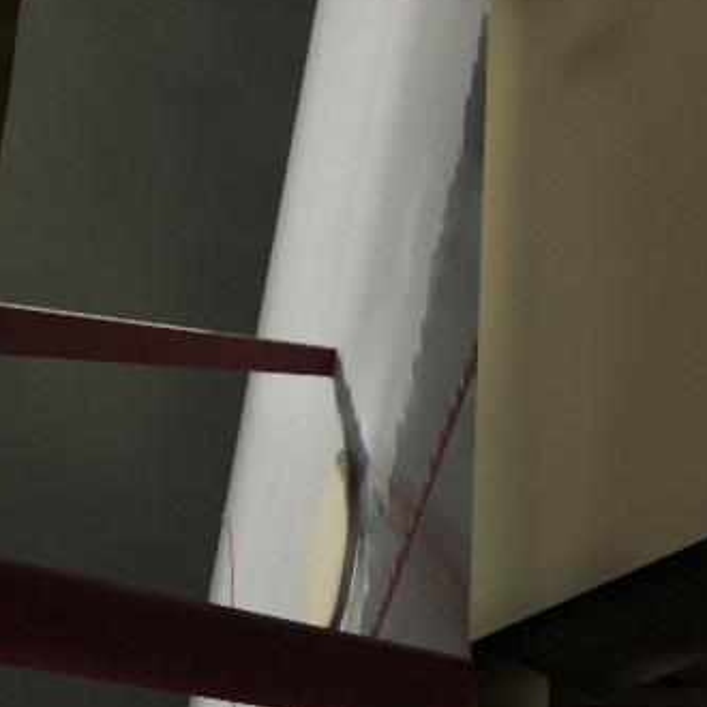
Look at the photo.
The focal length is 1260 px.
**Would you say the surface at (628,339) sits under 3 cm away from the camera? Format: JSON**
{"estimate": false}

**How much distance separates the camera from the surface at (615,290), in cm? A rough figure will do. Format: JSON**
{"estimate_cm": 6}

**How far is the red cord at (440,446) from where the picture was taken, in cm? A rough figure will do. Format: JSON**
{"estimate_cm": 96}

